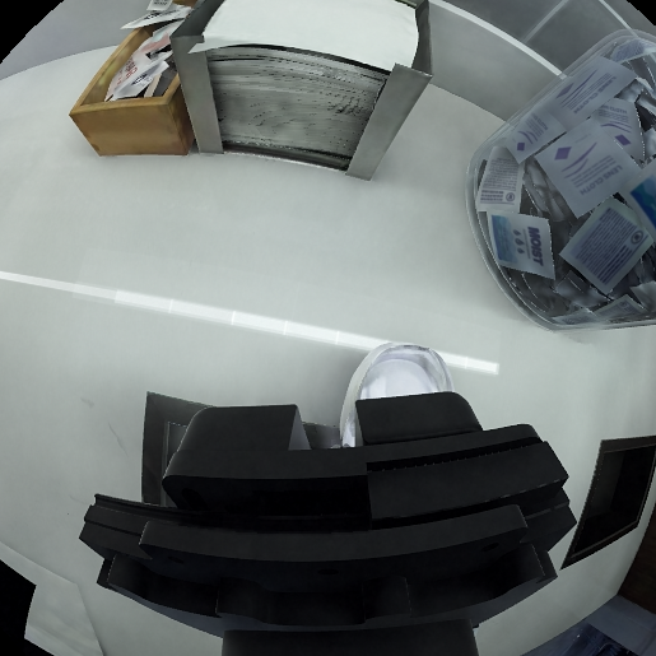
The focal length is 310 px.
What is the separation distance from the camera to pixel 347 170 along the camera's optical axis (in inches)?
8.53

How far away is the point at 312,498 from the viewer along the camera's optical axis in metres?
0.041

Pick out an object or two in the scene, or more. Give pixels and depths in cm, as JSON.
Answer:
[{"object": "sugar packet", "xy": [147, 61], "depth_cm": 14.1}, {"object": "metal napkin holder", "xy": [343, 19], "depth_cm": 11.5}]

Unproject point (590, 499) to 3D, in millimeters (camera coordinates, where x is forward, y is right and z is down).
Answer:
(240, 330, 214)

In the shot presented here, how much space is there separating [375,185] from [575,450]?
0.340m

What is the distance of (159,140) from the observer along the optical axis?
0.580ft

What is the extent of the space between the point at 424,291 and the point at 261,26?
8.29 inches

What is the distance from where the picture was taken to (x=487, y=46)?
17.6cm

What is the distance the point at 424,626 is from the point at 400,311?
0.649 ft

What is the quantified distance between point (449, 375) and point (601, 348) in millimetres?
267

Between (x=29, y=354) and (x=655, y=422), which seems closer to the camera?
(x=29, y=354)

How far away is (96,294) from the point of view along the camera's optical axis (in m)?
0.179

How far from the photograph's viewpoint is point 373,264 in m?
0.216

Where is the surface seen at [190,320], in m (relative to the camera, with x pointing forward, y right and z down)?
(0.190, -0.092, -0.006)

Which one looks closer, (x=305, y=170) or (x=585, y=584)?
(x=305, y=170)

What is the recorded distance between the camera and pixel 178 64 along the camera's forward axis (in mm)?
113

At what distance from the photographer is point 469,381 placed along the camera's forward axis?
0.221 metres

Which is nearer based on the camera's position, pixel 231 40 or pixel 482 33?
pixel 231 40
